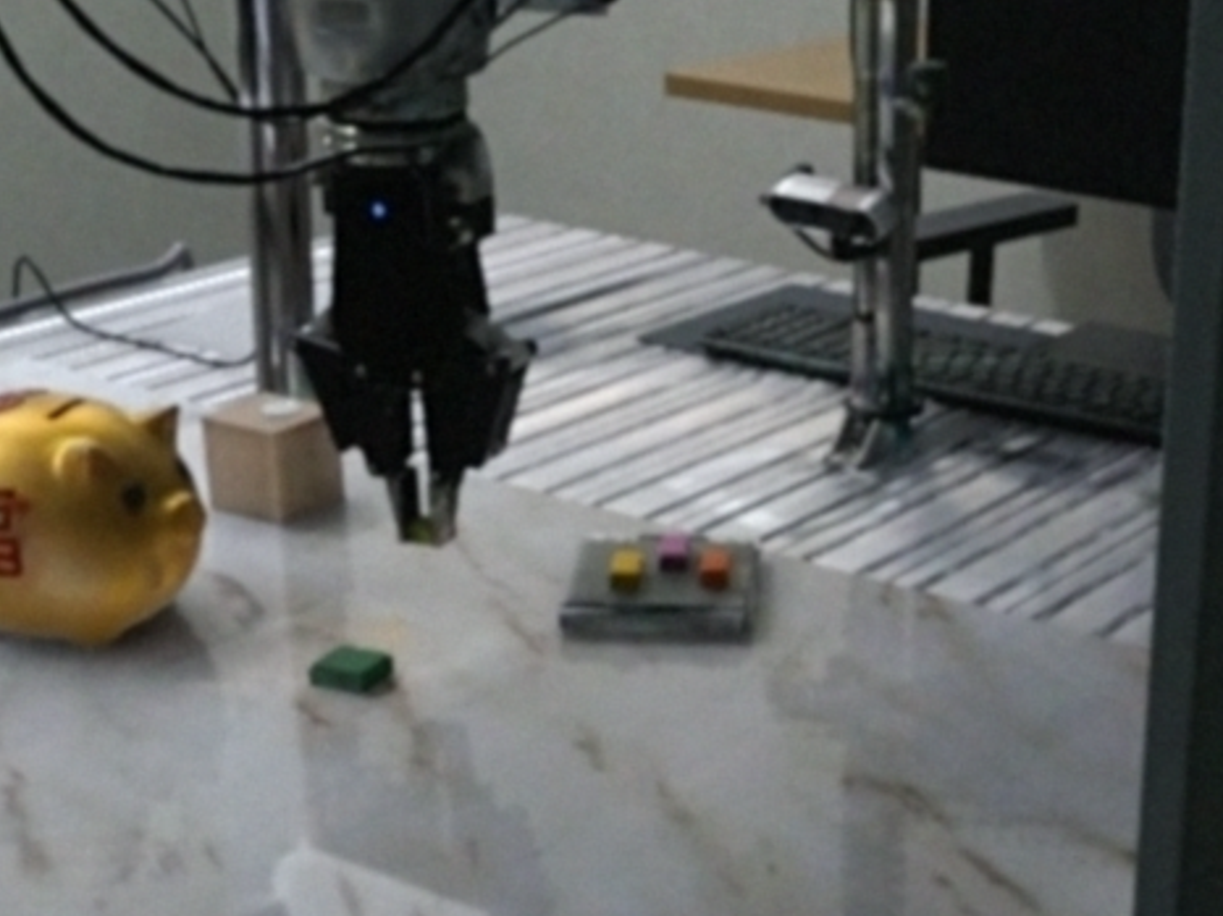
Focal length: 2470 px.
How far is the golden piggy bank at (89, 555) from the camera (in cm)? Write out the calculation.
Physical span: about 13.3 cm
Opposite edges: (89, 396), (89, 645)
Apparent span = 645 - 396 = 249 px
Distance = focal length * physical span / apparent span = 2470 * 13.3 / 249 = 131.9 cm
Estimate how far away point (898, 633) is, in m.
1.37
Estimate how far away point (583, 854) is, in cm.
111.9
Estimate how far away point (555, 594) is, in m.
1.40
